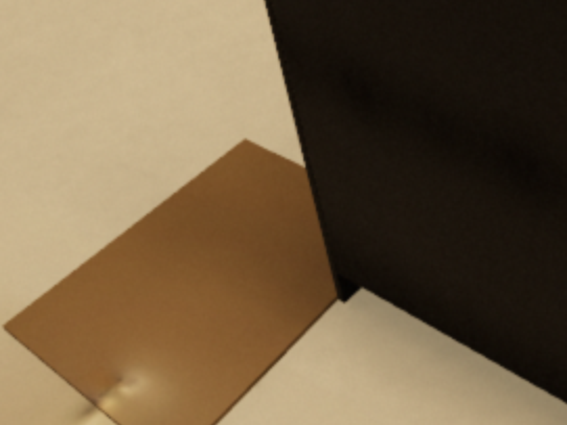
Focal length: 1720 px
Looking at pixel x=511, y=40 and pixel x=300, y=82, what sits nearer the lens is pixel x=511, y=40.
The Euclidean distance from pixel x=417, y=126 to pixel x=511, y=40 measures 0.17 m.
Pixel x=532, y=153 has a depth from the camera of 1.21 m.
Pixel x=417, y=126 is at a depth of 1.30 m.
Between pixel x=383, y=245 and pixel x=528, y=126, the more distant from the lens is pixel x=383, y=245.
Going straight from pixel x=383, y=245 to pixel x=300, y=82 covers 0.17 m.
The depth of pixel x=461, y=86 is 1.22 m.
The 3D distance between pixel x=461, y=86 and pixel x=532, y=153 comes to 0.07 m.
